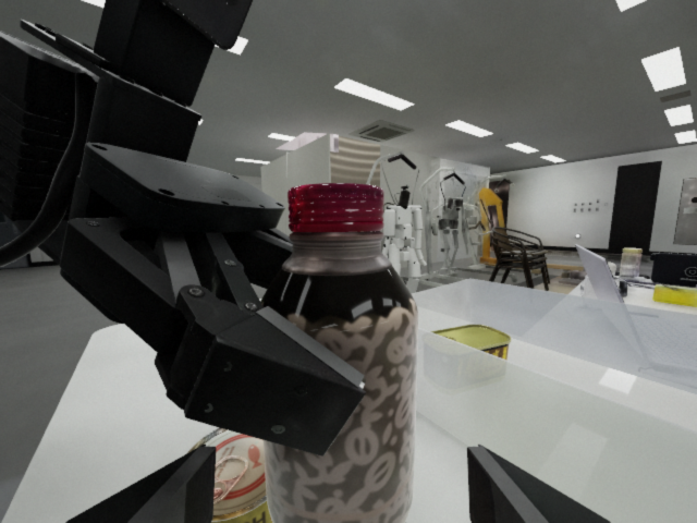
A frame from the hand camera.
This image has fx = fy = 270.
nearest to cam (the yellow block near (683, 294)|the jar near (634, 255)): the yellow block
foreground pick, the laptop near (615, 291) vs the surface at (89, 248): the surface at (89, 248)
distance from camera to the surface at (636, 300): 993 mm
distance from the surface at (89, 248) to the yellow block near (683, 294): 1476 mm
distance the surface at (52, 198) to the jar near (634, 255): 1868 mm
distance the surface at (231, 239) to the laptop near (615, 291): 744 mm
